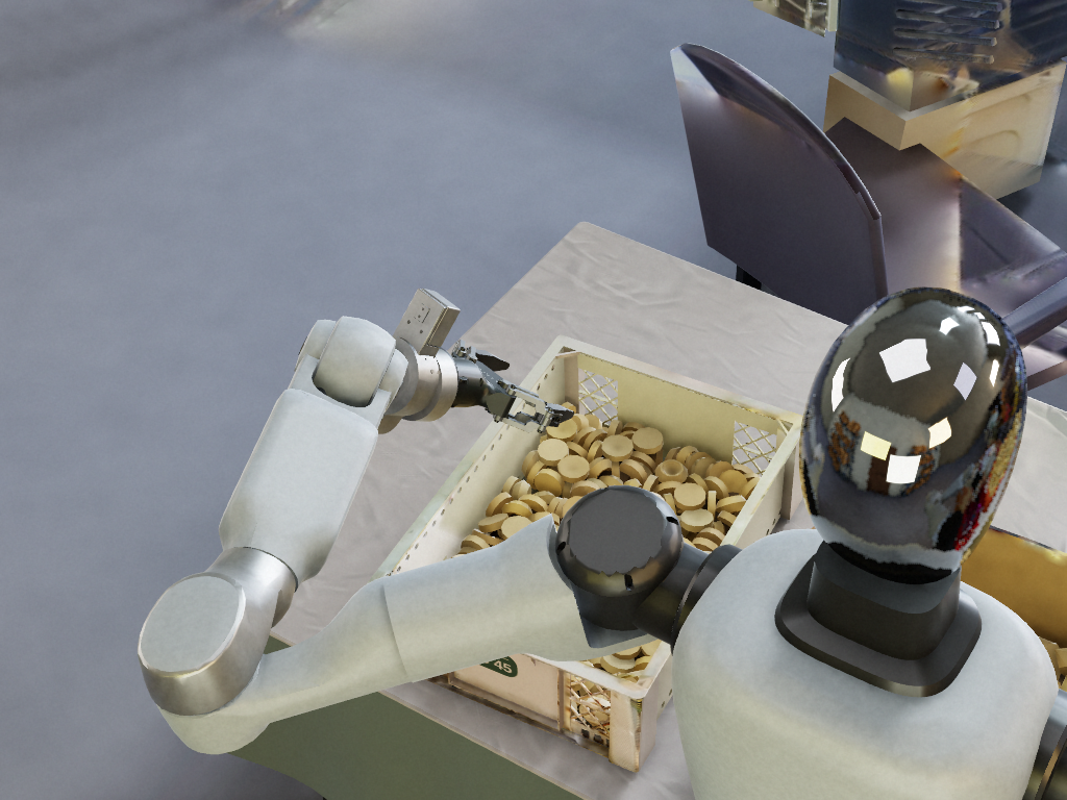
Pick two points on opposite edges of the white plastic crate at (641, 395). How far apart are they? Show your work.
Physical size ≈ 31.6 cm
Edges: (589, 343), (796, 508)
Size in pixels = √((796 − 589)² + (508 − 343)²) = 265 px
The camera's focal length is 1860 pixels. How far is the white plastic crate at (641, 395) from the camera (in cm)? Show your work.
Distance from the camera = focal length × physical size / size in pixels = 1860 × 31.6 / 265 = 221.8 cm
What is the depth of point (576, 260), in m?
2.577
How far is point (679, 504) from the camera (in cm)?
217.4
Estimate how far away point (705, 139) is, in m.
2.910
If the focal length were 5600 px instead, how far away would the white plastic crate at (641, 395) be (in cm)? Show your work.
Distance from the camera = focal length × physical size / size in pixels = 5600 × 31.6 / 265 = 667.8 cm
